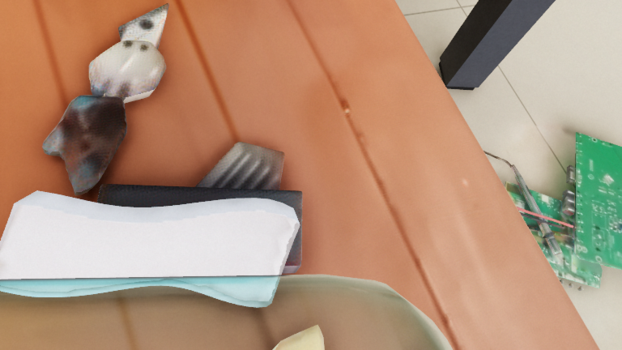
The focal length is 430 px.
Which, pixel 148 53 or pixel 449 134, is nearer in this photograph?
pixel 148 53

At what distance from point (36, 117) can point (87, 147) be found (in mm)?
28

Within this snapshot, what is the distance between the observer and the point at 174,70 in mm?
194

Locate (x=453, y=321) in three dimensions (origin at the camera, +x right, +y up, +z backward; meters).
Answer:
(0.056, -0.057, -0.170)

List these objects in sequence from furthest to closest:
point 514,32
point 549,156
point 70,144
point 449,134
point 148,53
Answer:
point 549,156, point 514,32, point 449,134, point 148,53, point 70,144

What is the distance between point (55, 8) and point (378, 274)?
0.18 metres

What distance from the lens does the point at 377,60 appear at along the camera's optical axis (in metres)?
0.22

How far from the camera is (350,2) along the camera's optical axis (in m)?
0.23

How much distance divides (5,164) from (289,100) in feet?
0.38

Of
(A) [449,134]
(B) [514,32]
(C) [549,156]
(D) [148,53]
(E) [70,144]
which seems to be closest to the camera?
(E) [70,144]

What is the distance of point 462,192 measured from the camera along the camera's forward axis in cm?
19.6

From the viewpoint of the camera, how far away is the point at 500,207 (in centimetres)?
19.6

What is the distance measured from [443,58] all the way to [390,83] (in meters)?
0.53

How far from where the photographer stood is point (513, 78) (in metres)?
0.74

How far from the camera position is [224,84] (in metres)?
0.20

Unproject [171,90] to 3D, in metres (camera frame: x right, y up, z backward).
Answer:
(-0.061, 0.037, -0.189)

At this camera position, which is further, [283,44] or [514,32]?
[514,32]

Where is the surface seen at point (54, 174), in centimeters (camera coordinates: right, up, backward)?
(-9.7, 0.0, -16.5)

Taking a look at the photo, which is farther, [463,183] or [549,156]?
[549,156]

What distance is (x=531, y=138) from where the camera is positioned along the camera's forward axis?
2.258 feet

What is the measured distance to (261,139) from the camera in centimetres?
18.8

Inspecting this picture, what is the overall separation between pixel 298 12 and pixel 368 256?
0.422 feet

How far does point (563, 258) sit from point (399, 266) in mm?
515
